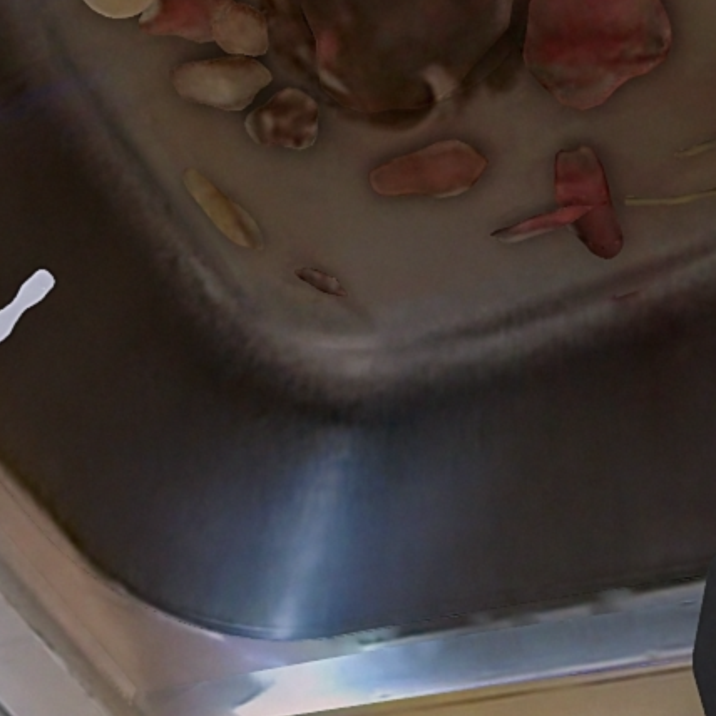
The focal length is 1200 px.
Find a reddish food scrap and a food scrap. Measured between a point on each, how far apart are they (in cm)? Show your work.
Reddish food scrap: pixel (457, 163), depth ~ 54.1 cm
Food scrap: pixel (427, 2), depth ~ 50.5 cm
Offset across the image ~ 6.6 cm
Depth offset = 54.1 - 50.5 = 3.6 cm
Distance = sqrt(offset across the image**2 + depth offset**2) = sqrt(6.6**2 + 3.6**2) = 7.5 cm
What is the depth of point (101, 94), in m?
0.571
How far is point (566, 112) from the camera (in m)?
0.521
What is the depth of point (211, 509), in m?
0.527
